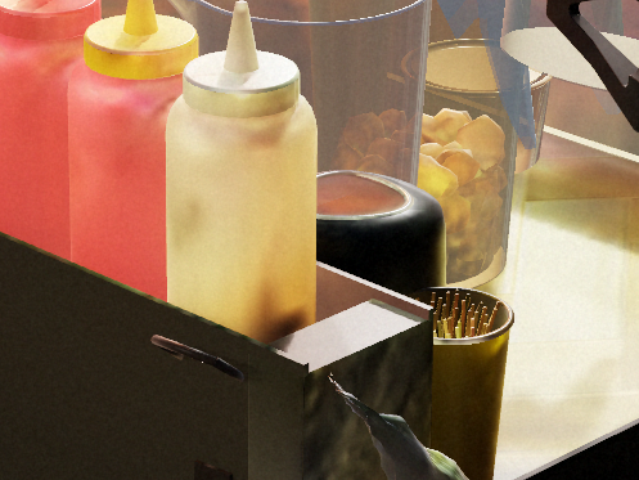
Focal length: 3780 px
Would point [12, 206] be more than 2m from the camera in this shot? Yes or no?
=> No.
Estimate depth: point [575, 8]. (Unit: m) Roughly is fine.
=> 1.5
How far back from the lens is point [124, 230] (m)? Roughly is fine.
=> 1.5
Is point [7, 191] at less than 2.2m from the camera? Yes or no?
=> Yes.
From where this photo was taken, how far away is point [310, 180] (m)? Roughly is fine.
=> 1.5
